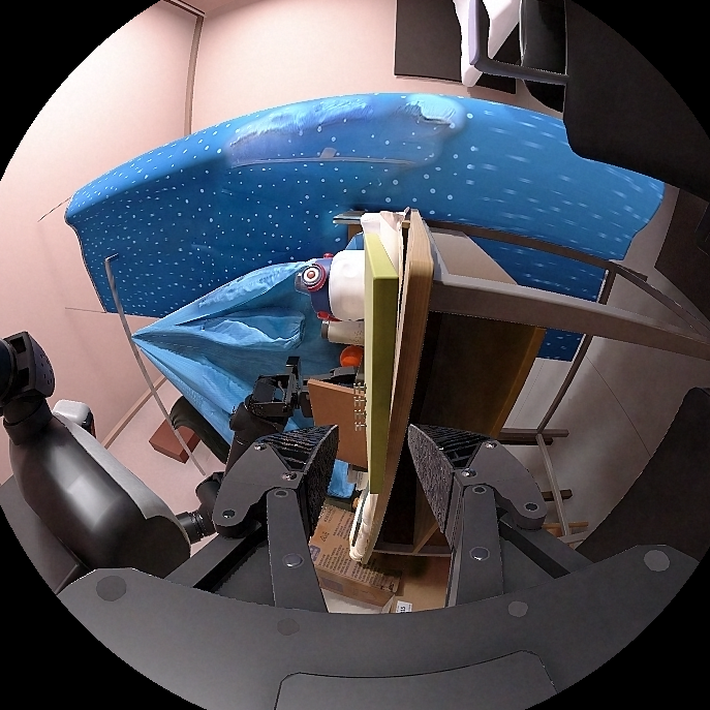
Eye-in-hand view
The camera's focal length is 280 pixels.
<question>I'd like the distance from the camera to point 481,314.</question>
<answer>About 7.6 in from the camera.</answer>
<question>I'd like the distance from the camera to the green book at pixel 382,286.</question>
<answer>About 4.8 in from the camera.</answer>
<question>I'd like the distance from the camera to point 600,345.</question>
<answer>About 26.9 in from the camera.</answer>
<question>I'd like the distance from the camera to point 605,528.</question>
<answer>About 11.3 in from the camera.</answer>
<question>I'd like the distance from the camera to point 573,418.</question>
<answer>About 31.8 in from the camera.</answer>
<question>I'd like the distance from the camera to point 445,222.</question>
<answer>About 20.8 in from the camera.</answer>
